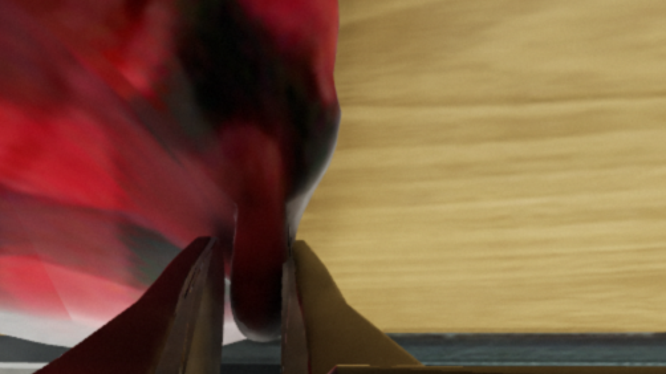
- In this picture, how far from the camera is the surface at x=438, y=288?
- About 8.5 inches
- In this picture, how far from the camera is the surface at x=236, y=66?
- About 4.9 inches
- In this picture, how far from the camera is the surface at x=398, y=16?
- About 5.5 inches
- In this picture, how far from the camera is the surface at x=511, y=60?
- About 5.8 inches
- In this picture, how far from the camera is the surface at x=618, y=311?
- About 8.5 inches
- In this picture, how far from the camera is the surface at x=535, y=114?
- About 6.2 inches
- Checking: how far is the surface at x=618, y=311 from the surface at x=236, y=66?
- About 5.4 inches
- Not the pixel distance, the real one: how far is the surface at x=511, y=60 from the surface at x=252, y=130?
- About 2.0 inches
